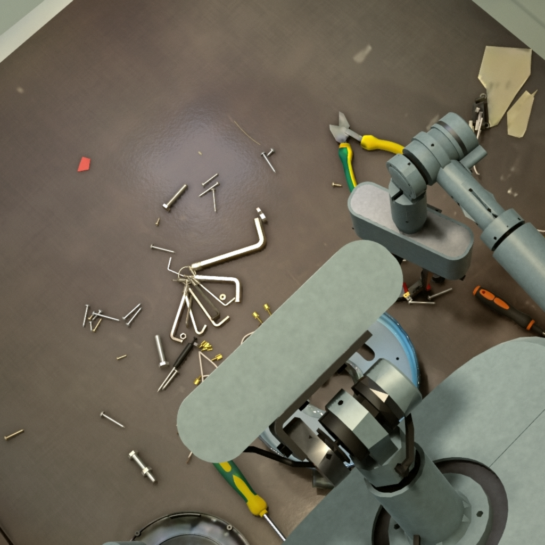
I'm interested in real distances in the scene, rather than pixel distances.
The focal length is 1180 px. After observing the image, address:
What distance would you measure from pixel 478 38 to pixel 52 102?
2.179 feet

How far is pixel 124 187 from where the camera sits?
1.784 meters

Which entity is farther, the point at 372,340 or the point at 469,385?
the point at 372,340

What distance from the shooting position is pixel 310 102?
1783 mm

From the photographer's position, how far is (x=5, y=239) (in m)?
1.785

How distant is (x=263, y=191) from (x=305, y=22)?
286mm

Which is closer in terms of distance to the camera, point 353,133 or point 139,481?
point 139,481

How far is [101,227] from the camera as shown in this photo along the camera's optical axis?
5.806 ft

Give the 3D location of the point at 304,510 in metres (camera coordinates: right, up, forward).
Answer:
(0.043, -0.319, 1.581)

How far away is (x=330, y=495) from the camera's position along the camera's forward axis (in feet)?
2.584

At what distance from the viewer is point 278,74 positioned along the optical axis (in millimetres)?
1805

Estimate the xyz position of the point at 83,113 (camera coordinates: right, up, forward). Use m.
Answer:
(-0.293, 0.247, 1.832)

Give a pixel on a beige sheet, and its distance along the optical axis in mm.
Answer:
(503, 65), 1749 mm

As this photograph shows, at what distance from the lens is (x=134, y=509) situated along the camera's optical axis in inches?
63.89

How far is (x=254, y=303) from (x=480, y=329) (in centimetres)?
32.3

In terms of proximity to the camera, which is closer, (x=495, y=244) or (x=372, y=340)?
(x=495, y=244)

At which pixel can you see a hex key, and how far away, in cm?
(225, 278), 170.7 cm

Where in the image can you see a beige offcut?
[520, 121]

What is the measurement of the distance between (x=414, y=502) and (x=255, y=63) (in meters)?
1.226

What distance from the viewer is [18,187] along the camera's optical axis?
71.19 inches
